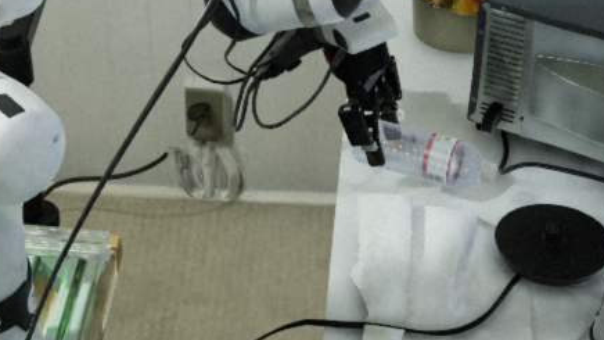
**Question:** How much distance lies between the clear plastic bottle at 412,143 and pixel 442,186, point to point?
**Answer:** About 0.09 metres.

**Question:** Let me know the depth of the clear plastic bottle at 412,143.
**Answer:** The depth is 1.75 metres.

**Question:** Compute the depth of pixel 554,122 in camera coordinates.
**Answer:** Approximately 1.80 metres.

